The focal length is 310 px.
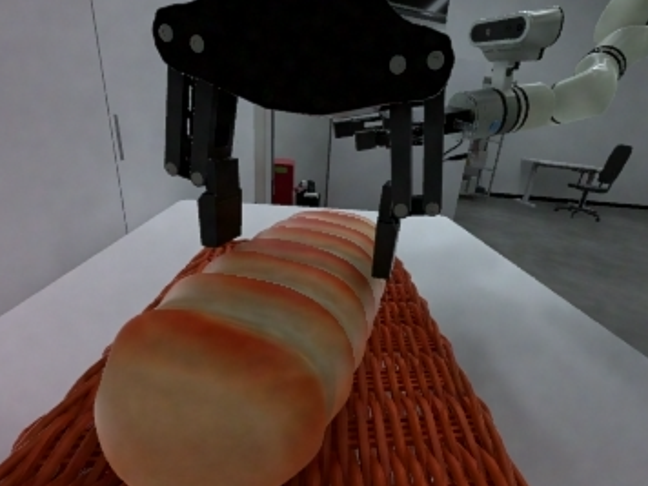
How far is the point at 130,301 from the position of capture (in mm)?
342

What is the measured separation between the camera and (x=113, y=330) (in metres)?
0.299

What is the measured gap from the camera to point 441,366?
0.121 m

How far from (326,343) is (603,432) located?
257 millimetres

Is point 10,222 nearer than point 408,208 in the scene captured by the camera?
No

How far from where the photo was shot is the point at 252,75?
9.6cm

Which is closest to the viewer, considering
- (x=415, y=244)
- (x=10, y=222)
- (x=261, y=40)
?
(x=261, y=40)

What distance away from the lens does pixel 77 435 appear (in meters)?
0.100

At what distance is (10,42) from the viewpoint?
1.027 ft

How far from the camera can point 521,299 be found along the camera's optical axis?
36.3cm

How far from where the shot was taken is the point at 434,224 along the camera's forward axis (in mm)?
655

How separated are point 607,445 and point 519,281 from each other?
262 mm

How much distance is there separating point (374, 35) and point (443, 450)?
0.409 ft

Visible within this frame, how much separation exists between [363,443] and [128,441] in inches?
2.39

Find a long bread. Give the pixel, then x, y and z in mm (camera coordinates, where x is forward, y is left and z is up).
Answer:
[244,372], at (67, 15, -26)

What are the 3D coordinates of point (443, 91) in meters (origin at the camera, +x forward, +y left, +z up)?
(0.083, -0.035, 0.044)

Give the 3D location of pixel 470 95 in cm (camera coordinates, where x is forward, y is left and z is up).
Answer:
(32.8, -17.2, 17.0)

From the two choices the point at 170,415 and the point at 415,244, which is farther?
the point at 415,244
